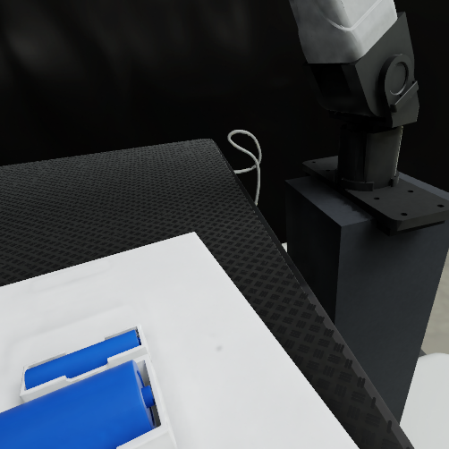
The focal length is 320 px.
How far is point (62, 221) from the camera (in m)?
0.344
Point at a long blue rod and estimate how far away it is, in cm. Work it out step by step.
Location: (34, 376)
Opposite edges: (78, 350), (86, 371)
Span in the image = √((86 − 78)² + (371 − 350)²) = 22 px
True span ≈ 1.1 cm
Depth = focal length × true span ÷ span in the image = 320 × 1.1 ÷ 22 = 16.0 cm
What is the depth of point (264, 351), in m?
0.168
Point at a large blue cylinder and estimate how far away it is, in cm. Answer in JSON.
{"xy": [44, 431], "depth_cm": 10.6}
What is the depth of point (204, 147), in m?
0.581
